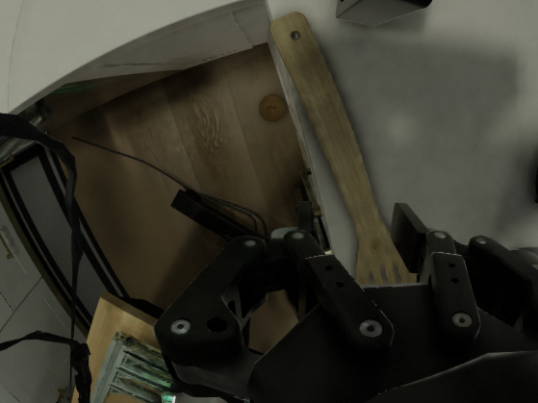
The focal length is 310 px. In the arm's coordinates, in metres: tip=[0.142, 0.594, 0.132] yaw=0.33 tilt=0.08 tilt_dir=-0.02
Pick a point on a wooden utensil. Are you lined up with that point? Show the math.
Wooden utensil: at (332, 113)
Going straight down, the gripper lands at: (326, 169)
Gap right in the image: about 0.001 m
Gap up in the image: about 0.046 m
Image right, in the arm's axes = (cos(yaw), sin(yaw)) = (cos(0.33), sin(0.33)) = (0.946, 0.324)
Image up, in the arm's axes = (-sin(yaw), cos(yaw)) = (-0.324, 0.946)
Move = gap right * image right + gap up * image up = 0.001 * (0.946, 0.324) + 0.046 * (-0.324, 0.946) = (-0.014, 0.044) m
New position = tip + move = (0.142, 0.594) + (-0.014, 0.044) = (0.128, 0.638) m
Distance to move = sqrt((-0.014)^2 + 0.044^2) = 0.046 m
Lined up (within 0.02 m)? 0.046 >= 0.02, so no
